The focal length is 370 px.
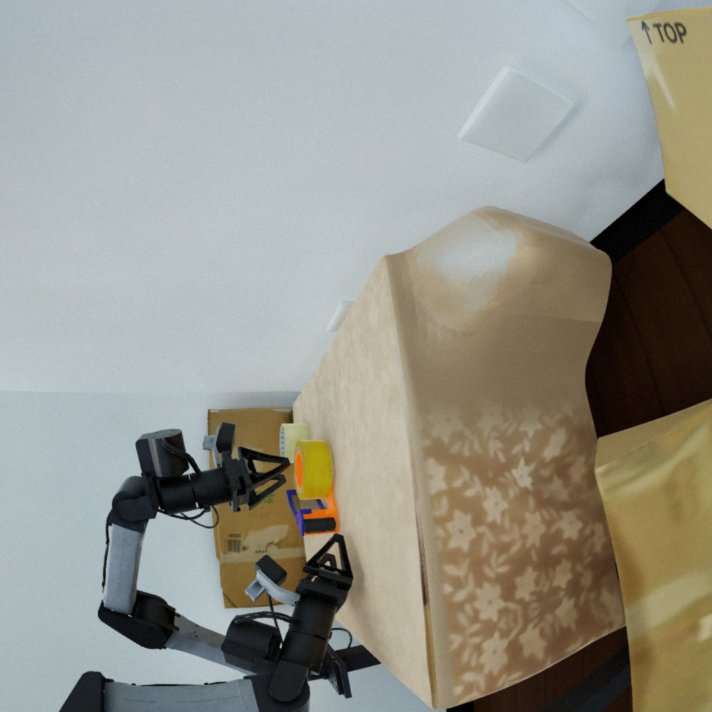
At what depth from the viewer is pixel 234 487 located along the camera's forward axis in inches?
18.98

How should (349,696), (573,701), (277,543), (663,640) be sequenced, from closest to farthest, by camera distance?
(663,640) < (573,701) < (349,696) < (277,543)

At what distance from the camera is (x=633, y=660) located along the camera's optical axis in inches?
7.20

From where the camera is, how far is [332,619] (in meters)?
0.409

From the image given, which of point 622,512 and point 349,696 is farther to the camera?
point 349,696

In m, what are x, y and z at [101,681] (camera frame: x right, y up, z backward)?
(-0.284, -0.364, -0.225)

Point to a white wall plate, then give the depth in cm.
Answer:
[502,119], 27.1 cm

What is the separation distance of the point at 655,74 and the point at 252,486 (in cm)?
64.1

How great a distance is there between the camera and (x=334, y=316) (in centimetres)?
60.3

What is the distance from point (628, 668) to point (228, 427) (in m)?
0.730

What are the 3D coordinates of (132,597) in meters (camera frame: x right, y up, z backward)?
(-0.368, -0.398, -0.440)

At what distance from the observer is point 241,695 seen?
0.273 metres

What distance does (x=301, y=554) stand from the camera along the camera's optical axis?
0.809 m

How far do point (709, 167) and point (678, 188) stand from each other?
0.062 metres

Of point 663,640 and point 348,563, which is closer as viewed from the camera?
point 663,640

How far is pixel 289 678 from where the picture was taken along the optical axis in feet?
0.996

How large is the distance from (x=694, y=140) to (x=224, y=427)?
0.669 meters

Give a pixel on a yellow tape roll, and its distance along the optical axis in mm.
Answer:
(315, 457), 574 mm

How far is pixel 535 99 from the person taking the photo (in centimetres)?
24.7
